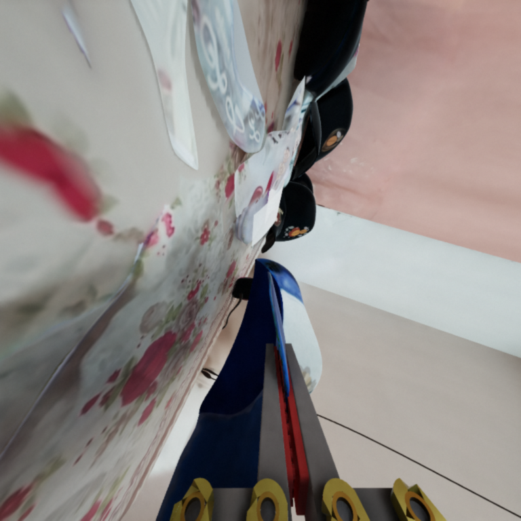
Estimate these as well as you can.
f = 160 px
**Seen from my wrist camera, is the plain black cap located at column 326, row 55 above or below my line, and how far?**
332 millimetres up

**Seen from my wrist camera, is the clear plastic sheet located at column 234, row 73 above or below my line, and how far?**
202 millimetres up

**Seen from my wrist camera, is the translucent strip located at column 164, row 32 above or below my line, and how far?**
174 millimetres up

